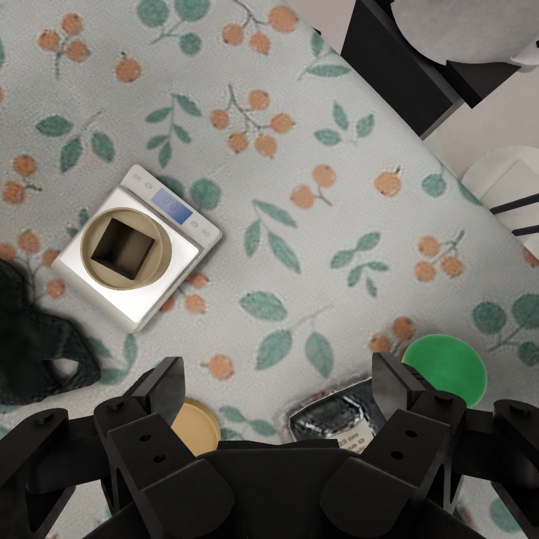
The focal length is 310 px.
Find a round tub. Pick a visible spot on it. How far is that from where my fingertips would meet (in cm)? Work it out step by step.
Where the fingertips would meet: at (277, 369), depth ≈ 14.7 cm
Round tub: at (126, 244), depth ≈ 27.4 cm
Forward = object depth - fingertip depth = 27.4 - 14.7 = 12.7 cm
Right of the fingertips ≈ -13.0 cm
Down from the fingertips ≈ -6.9 cm
Total distance = sqrt(forward^2 + right^2 + down^2) = sqrt(12.7^2 + (-13.0)^2 + (-6.9)^2) = 19.4 cm
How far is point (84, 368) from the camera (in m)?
0.27
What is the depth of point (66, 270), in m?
0.28
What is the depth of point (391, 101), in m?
0.36
